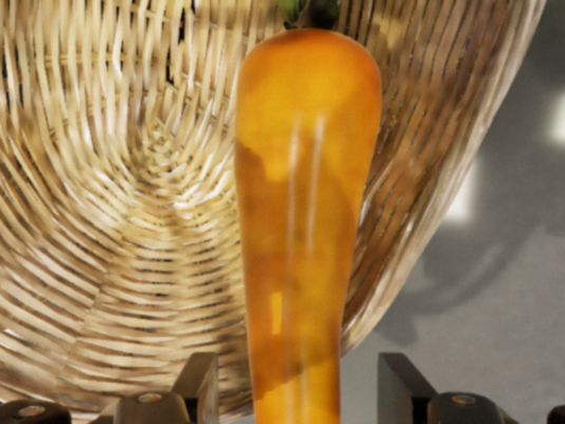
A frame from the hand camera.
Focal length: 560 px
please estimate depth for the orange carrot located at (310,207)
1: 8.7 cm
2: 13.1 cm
2: 13.1 cm
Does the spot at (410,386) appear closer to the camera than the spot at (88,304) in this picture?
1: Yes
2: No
1: Yes
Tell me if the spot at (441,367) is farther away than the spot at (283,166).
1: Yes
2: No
1: Yes
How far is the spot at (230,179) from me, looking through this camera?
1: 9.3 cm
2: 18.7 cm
2: 18.7 cm
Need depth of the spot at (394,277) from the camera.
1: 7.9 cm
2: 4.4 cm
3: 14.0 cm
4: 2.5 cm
3: 14.0 cm
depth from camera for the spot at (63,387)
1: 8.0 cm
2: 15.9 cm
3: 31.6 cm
2: 15.9 cm
